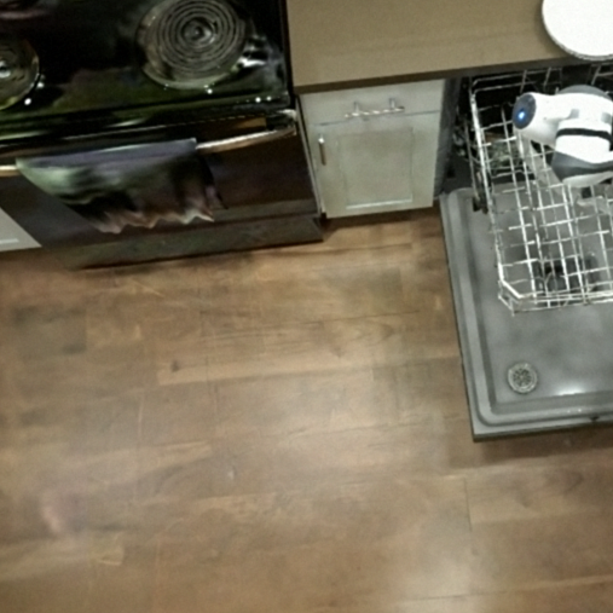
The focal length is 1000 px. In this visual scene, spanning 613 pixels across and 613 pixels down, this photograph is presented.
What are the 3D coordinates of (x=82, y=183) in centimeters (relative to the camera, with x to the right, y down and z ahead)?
(-47.8, -26.4, 212.9)

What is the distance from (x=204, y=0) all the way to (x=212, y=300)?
3.315ft

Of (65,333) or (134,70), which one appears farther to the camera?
(65,333)

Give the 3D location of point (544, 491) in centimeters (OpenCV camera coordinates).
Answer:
(62.6, 48.5, 263.7)

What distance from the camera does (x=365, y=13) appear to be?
2.028 metres

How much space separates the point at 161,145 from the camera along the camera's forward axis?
2.049 m

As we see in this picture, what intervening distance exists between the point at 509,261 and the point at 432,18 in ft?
2.710

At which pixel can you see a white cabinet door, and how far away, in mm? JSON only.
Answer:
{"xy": [358, 169], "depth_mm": 2476}

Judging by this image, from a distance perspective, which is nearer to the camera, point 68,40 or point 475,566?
point 68,40

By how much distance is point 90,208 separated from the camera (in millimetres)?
2250

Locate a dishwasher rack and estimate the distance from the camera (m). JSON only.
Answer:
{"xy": [537, 165], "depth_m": 2.278}

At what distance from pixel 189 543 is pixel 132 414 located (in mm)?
385

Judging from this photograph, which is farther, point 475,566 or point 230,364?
point 230,364

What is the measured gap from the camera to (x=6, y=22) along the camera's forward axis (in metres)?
2.097

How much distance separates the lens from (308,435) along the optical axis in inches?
107.42

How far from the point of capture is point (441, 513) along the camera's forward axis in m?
2.645

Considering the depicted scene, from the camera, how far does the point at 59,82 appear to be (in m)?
2.049

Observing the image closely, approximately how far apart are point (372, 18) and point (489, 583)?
1.457 metres

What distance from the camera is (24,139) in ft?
6.810
